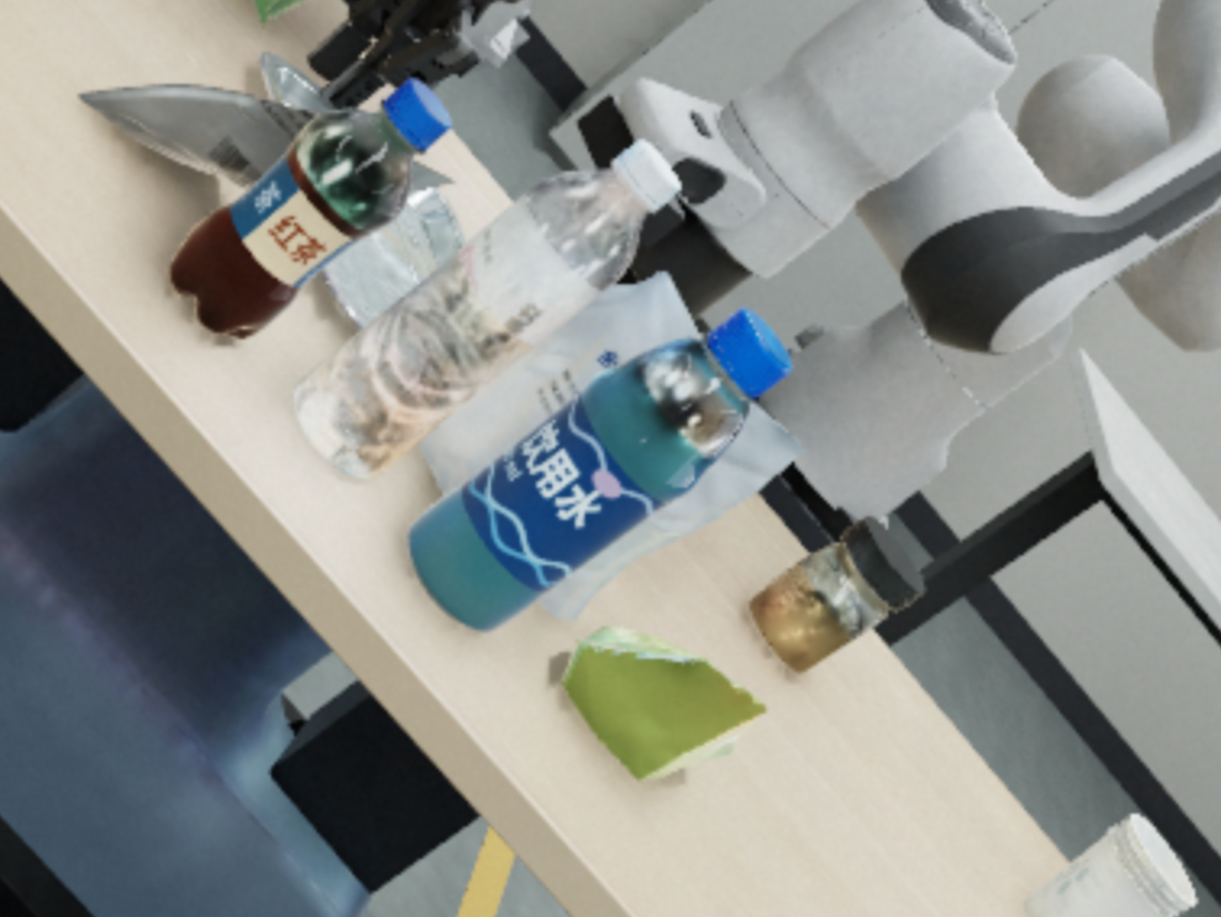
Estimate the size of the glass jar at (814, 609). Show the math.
Actual span ≈ 7.7 cm
Edge pixels: (765, 643), (862, 577)
Span in the image = sqrt((862 - 765)^2 + (643 - 577)^2) = 117 px
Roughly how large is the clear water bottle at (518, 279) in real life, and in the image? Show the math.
Actual span ≈ 20.0 cm
Edge pixels: (313, 447), (632, 187)
Span in the image = sqrt((632 - 313)^2 + (447 - 187)^2) = 412 px
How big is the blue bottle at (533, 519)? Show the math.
Actual span ≈ 18.1 cm
Edge pixels: (432, 600), (723, 369)
Span in the image = sqrt((723 - 432)^2 + (600 - 369)^2) = 372 px
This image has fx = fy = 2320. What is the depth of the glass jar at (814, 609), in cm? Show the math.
Distance = focal length * actual span / span in the image = 2320 * 7.7 / 117 = 152.7 cm
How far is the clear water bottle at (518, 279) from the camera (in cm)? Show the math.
Distance = focal length * actual span / span in the image = 2320 * 20.0 / 412 = 112.6 cm
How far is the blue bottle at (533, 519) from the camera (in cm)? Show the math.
Distance = focal length * actual span / span in the image = 2320 * 18.1 / 372 = 112.9 cm
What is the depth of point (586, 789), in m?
1.150
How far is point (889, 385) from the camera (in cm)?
182.6
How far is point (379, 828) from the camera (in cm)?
199.5
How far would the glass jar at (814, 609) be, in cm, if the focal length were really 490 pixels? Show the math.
Distance = focal length * actual span / span in the image = 490 * 7.7 / 117 = 32.2 cm
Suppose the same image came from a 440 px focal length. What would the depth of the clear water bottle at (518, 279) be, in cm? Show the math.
Distance = focal length * actual span / span in the image = 440 * 20.0 / 412 = 21.4 cm
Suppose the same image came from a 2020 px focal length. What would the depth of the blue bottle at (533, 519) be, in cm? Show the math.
Distance = focal length * actual span / span in the image = 2020 * 18.1 / 372 = 98.3 cm
